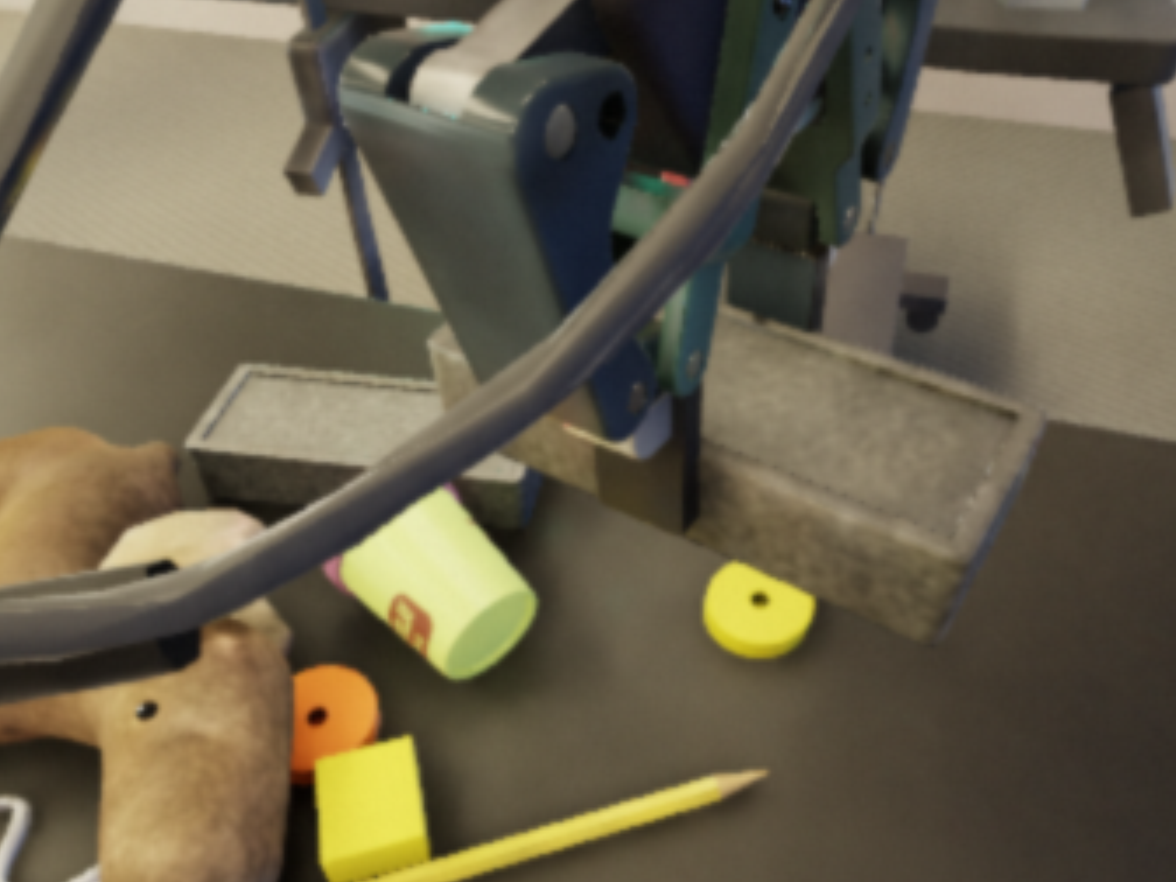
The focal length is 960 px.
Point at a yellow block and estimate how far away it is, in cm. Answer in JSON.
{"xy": [369, 778], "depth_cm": 26.7}
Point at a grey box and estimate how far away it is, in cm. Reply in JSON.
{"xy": [792, 498], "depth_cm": 17.7}
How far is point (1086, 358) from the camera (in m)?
1.598
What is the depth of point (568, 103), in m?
0.106
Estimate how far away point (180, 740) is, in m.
0.237
